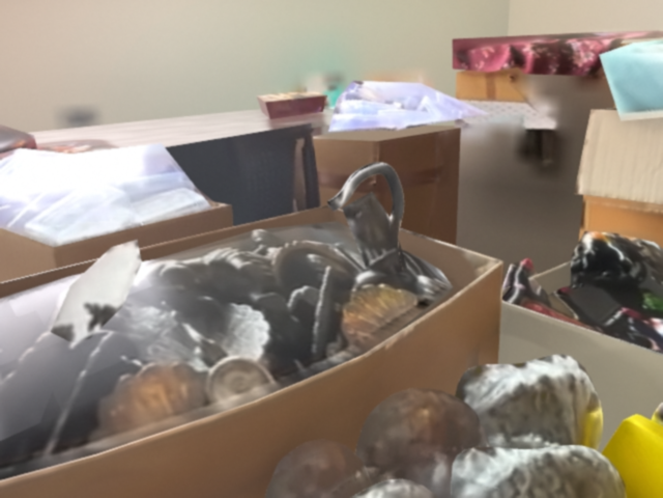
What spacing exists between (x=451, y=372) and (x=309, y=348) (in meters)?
0.109

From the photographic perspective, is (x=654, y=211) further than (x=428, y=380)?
Yes

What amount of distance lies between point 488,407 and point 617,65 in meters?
0.447

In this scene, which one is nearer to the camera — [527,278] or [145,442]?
[145,442]

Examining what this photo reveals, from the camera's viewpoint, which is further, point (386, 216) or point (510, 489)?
point (386, 216)

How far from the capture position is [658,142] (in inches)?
24.28

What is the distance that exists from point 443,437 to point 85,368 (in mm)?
200

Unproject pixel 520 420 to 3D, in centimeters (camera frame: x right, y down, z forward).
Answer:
(10.7, 9.7, 35.4)

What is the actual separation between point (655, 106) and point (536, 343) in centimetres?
29.8

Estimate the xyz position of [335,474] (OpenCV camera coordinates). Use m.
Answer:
(0.002, 0.107, 0.299)

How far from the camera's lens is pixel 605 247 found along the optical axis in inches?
22.84

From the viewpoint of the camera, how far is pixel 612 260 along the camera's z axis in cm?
56.9

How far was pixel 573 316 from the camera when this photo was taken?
0.498 metres

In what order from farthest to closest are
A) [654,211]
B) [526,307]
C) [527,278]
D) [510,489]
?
[654,211], [527,278], [526,307], [510,489]

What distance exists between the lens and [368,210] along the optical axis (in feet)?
1.662

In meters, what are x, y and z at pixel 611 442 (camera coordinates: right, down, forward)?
(0.156, 0.107, 0.349)

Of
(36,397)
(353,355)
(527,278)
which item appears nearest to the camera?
(36,397)

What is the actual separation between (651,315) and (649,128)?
8.73 inches

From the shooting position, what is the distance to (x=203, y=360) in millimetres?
361

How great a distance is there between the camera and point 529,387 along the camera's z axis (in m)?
0.359

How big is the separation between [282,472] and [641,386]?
0.858 feet

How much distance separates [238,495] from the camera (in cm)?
30.1

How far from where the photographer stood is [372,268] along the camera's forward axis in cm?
50.8
